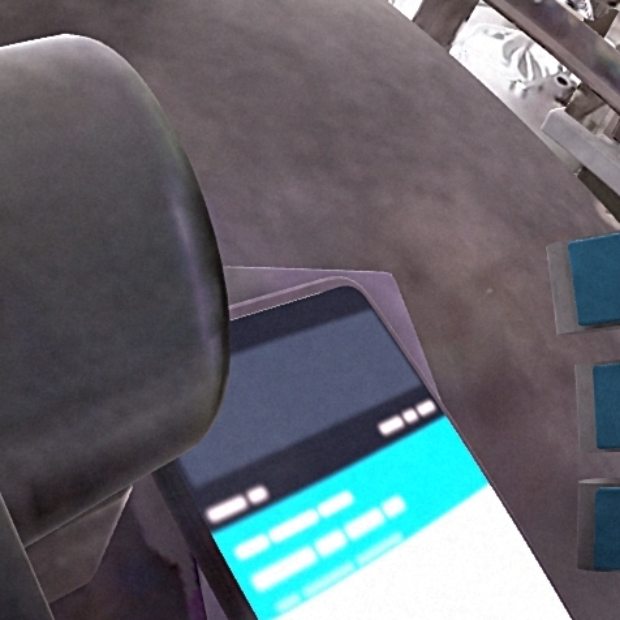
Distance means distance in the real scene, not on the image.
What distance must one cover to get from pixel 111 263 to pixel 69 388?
1.0 centimetres

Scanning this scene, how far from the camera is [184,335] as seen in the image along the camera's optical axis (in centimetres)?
5.3

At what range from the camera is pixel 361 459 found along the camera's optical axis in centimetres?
14.2

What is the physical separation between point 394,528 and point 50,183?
114mm

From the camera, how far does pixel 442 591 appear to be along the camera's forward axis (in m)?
0.13

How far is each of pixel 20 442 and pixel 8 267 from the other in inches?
0.52

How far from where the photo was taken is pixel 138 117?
51 millimetres

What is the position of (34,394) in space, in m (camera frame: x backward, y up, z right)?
(-0.044, -0.006, -0.020)

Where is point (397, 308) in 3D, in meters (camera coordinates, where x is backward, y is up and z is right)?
(-0.190, 0.001, 0.026)

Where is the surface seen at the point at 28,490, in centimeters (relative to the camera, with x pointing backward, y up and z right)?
(-4.6, -1.4, -2.2)

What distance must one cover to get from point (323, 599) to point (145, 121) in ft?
0.34

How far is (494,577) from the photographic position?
0.14 metres

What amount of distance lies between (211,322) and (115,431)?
0.01 metres

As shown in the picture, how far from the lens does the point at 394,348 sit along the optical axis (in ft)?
0.54

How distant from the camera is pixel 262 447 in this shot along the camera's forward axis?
0.13m

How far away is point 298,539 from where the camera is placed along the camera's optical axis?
0.12m

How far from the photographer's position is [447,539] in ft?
0.45
